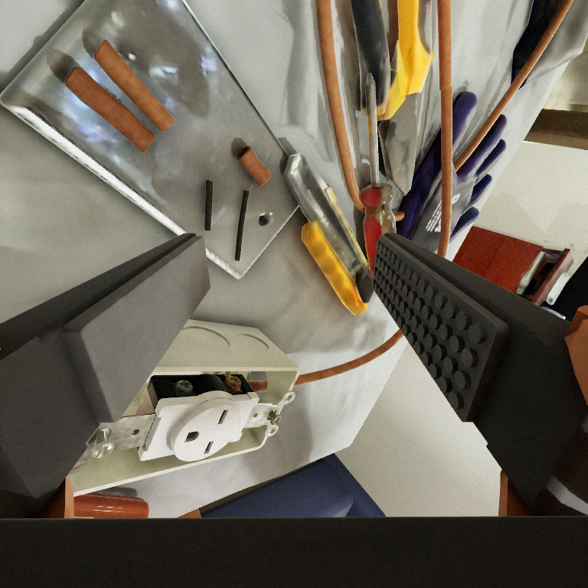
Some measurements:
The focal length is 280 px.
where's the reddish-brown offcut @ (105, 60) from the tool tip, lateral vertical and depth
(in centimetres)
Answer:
Left by 5.9 cm, then up by 6.4 cm, then forward by 0.8 cm
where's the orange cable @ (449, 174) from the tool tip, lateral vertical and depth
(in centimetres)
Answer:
Right by 11.8 cm, then up by 2.7 cm, then forward by 12.1 cm
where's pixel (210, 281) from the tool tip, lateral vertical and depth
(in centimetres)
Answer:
Left by 4.6 cm, then down by 2.7 cm, then forward by 4.3 cm
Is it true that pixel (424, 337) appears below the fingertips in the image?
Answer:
Yes
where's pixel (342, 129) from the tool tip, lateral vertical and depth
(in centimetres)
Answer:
Right by 3.0 cm, then up by 5.2 cm, then forward by 7.9 cm
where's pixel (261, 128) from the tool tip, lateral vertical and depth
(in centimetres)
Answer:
Left by 1.4 cm, then up by 4.9 cm, then forward by 5.0 cm
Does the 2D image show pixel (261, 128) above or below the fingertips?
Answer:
Above
